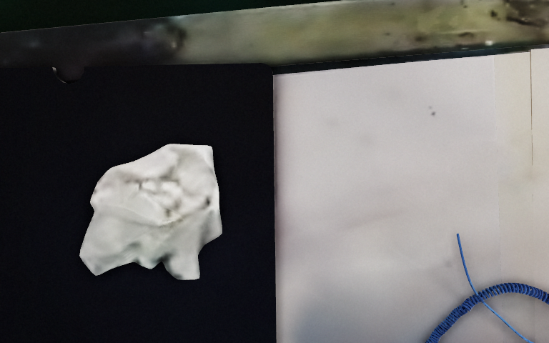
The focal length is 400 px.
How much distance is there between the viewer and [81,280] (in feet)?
1.303

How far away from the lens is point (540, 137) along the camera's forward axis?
0.365 metres

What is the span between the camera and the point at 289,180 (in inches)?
14.99

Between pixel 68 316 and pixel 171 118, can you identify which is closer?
pixel 171 118

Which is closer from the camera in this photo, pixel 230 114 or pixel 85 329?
pixel 230 114

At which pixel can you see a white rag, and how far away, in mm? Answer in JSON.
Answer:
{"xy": [173, 228], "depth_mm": 379}

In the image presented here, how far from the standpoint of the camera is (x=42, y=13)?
0.393 metres

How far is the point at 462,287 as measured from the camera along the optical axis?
0.385 meters

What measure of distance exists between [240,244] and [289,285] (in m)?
0.063

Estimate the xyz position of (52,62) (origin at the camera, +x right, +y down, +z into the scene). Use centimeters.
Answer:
(-20.9, -10.2, 37.8)

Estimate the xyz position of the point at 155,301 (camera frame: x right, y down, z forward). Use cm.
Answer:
(-11.7, 12.8, 39.6)

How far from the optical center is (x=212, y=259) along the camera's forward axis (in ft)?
1.273

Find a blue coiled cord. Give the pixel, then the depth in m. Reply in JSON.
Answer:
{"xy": [437, 334], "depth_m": 0.385}

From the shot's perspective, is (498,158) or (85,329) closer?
(498,158)

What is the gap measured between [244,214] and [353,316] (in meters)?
0.147

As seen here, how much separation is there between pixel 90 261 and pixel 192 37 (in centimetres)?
23.5

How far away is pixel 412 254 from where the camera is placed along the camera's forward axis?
0.383 meters

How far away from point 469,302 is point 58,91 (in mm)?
434

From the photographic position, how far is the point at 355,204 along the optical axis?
381 millimetres
